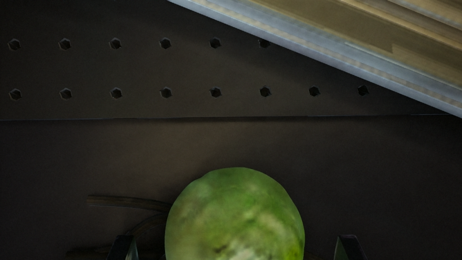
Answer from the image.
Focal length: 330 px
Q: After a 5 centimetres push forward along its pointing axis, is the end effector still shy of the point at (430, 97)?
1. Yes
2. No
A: 2
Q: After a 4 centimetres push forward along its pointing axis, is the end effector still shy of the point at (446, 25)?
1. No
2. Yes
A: 1
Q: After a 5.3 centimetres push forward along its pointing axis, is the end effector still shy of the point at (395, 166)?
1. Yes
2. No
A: 2
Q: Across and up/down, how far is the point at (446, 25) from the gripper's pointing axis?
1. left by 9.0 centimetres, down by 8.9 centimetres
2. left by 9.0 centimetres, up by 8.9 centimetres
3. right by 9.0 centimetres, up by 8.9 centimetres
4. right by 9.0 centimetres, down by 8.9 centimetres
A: 3
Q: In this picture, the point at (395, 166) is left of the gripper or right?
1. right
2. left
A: 1
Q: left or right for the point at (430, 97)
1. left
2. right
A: 2
